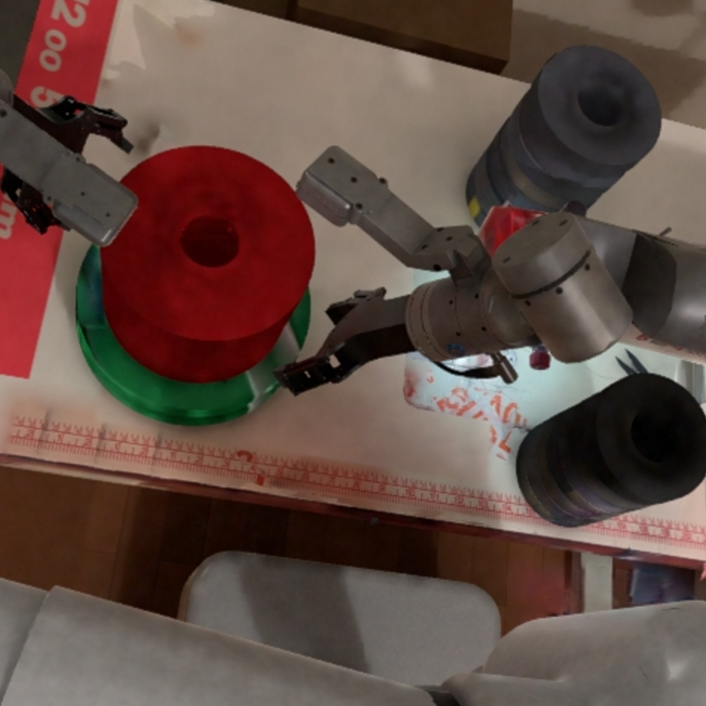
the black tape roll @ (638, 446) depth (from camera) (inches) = 34.8
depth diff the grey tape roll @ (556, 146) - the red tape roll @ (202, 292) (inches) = 4.5
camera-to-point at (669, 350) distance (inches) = 33.8
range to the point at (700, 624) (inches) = 15.0
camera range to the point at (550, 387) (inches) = 39.4
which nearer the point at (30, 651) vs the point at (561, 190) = point at (30, 651)
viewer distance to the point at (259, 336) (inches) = 30.0
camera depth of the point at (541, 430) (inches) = 36.5
